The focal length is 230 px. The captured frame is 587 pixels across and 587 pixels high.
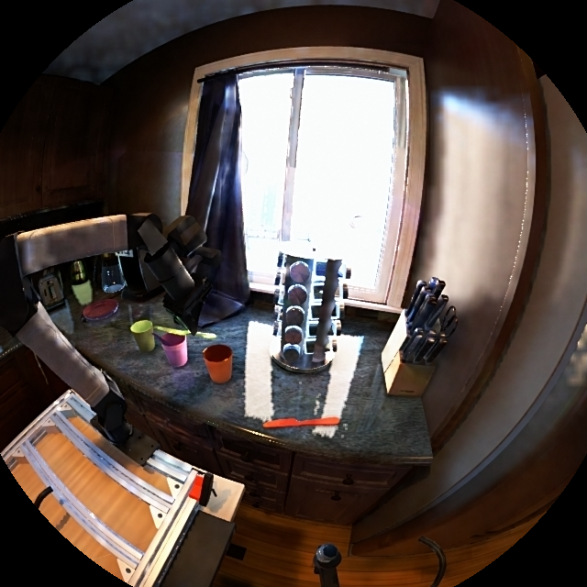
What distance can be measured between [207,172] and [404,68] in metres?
0.926

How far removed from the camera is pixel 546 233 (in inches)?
7.61

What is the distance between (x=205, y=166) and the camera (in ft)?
2.454

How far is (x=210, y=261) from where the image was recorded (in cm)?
44.3

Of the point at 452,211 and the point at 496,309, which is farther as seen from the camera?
the point at 452,211

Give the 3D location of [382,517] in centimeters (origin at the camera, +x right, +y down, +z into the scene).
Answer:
(31.6, 79.3, 49.3)

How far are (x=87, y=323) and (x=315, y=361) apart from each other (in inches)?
37.16

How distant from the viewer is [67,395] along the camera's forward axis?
37.9 cm

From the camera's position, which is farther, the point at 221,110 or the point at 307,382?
the point at 221,110

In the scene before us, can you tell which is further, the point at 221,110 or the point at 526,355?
the point at 221,110

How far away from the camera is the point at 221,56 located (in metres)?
0.640

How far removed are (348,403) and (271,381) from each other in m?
0.211

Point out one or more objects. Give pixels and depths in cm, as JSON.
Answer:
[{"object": "orange cup", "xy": [221, 359], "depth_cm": 59.2}, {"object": "wooden knife block", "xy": [413, 369], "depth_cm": 50.0}, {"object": "window", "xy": [289, 198], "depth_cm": 88.2}]

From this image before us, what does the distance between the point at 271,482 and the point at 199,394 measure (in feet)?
1.282

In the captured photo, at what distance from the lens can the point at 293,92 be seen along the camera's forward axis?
2.268 ft

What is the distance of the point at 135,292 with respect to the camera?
94.4 centimetres

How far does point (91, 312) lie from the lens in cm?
78.0

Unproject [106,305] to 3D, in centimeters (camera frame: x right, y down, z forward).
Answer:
(-89.9, 6.0, 85.5)
